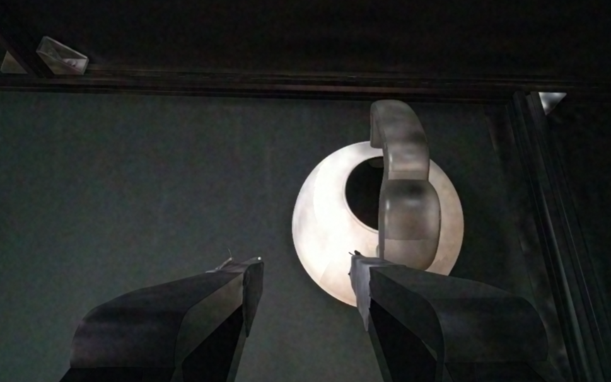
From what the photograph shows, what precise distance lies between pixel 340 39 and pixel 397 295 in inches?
10.78

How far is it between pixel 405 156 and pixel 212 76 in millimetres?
232

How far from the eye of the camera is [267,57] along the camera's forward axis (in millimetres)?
347

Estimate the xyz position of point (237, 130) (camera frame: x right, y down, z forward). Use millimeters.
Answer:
(-61, -54, 337)

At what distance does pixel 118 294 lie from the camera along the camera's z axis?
27.4 cm

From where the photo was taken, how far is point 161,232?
29.4cm

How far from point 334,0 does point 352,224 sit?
0.579 feet

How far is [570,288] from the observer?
25.4 centimetres

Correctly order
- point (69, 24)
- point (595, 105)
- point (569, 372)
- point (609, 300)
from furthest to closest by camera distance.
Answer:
point (595, 105)
point (69, 24)
point (609, 300)
point (569, 372)

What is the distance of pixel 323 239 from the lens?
0.234 m

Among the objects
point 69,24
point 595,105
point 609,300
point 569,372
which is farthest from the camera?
point 595,105

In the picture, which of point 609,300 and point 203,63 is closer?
point 609,300

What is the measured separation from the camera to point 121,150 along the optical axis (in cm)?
32.9

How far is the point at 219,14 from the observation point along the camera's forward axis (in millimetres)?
303

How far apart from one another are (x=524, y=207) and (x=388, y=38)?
0.177 meters

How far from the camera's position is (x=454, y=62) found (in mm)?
344

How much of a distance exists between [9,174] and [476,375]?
1.242 feet

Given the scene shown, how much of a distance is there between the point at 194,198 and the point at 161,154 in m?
0.054

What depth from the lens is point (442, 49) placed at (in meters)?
0.326

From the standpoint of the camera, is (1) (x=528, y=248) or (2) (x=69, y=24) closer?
(1) (x=528, y=248)

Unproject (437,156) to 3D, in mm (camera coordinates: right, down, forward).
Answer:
(113, -30, 324)

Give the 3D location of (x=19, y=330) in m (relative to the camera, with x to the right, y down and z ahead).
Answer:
(-0.197, 0.096, 0.263)

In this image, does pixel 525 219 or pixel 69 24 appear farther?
pixel 69 24
